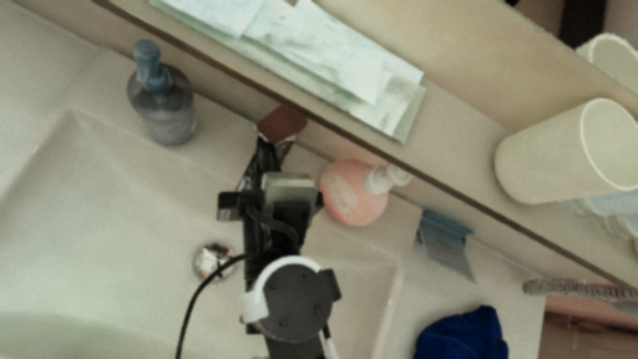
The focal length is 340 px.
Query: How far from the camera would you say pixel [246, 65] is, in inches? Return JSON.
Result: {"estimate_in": 11.6}
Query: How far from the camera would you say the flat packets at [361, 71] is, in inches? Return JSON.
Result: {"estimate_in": 12.0}
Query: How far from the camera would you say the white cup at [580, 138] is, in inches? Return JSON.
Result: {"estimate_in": 10.6}
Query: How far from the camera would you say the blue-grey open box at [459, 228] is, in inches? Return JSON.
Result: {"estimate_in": 25.5}
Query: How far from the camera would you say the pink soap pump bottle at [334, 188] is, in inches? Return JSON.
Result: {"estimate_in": 19.6}
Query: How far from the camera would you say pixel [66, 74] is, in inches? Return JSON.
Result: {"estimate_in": 21.2}
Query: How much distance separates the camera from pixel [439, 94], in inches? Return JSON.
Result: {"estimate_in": 14.1}
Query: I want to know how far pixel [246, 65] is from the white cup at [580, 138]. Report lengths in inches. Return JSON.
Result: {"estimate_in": 11.1}
